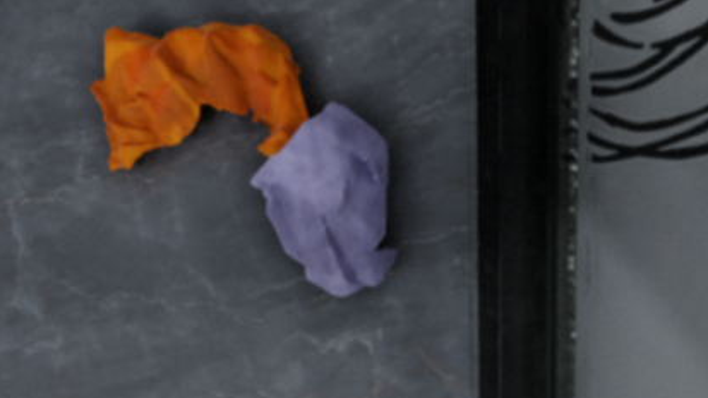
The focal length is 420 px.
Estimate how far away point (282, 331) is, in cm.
17.9
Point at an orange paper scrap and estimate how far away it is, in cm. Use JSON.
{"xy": [174, 66], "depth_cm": 15.4}
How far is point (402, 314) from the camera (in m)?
0.18
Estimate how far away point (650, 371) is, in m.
0.16
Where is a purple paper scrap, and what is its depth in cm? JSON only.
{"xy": [333, 241], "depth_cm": 15.7}
